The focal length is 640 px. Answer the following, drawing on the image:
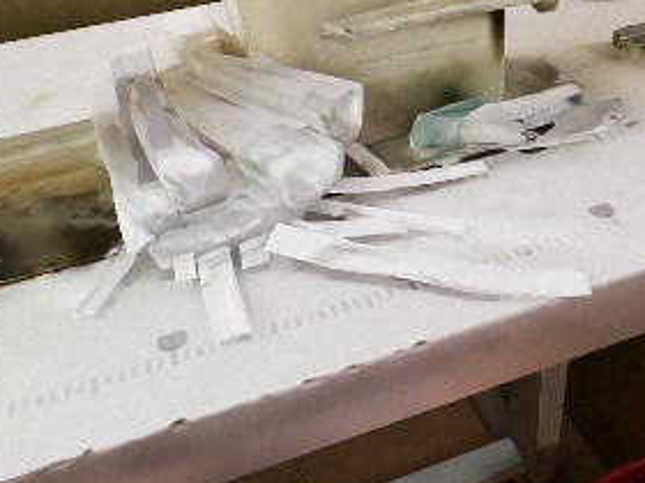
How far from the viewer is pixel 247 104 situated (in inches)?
13.05

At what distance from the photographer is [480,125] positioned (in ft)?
1.138

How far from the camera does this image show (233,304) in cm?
27.0

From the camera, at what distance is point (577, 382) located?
0.990 m

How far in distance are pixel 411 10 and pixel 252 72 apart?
0.087 m

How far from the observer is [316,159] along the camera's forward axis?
0.974 ft

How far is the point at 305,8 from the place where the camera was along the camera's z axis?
321 millimetres

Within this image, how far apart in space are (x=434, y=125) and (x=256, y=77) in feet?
0.321

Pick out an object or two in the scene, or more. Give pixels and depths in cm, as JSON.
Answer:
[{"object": "pale teal scrap", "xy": [431, 125], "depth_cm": 34.3}]

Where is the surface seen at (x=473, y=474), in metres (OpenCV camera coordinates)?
(0.228, 0.341, 0.923)

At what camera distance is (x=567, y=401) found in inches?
41.00

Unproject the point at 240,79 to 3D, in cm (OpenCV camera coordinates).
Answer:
(-4.0, -8.6, 33.8)

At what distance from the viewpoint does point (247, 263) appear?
0.293 metres

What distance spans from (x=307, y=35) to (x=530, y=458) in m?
0.779
